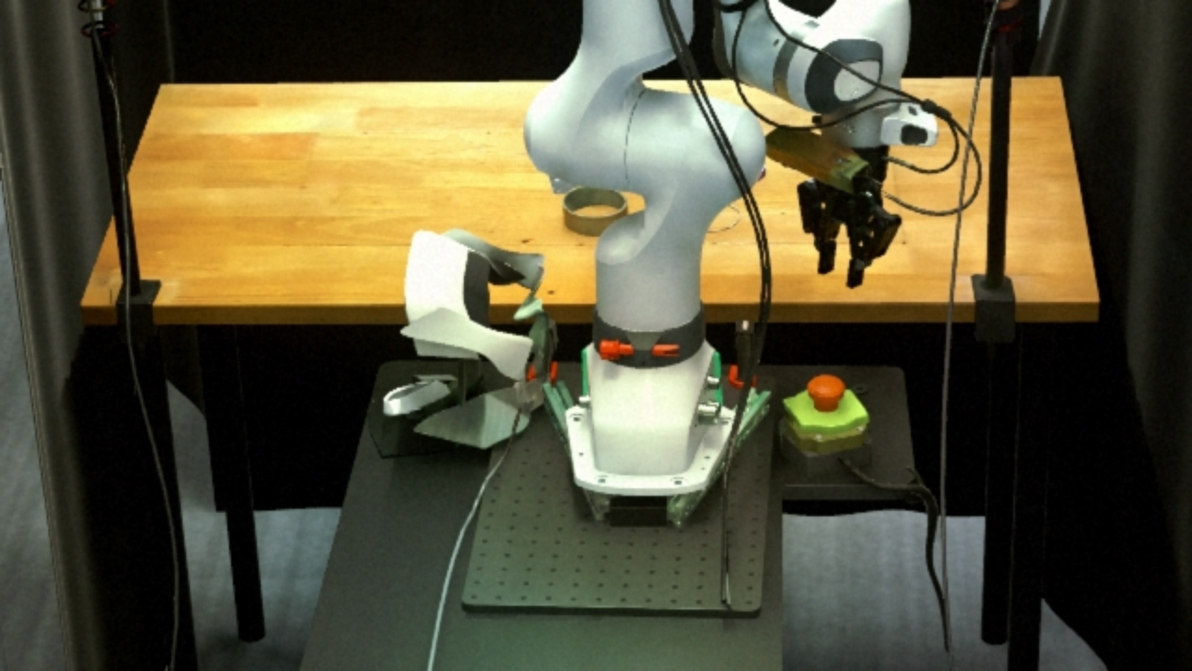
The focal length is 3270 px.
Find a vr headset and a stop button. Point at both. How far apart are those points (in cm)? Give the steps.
Vr headset: pixel (462, 330), depth ≈ 345.7 cm
Stop button: pixel (816, 431), depth ≈ 351.2 cm
Offset across the image ≈ 39.3 cm
Depth offset = 351.2 − 345.7 = 5.5 cm
Total distance = √(offset across the image² + depth offset²) = √(39.3² + 5.5²) = 39.7 cm
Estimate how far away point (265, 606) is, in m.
4.823
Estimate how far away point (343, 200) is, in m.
4.078
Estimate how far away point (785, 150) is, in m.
3.612
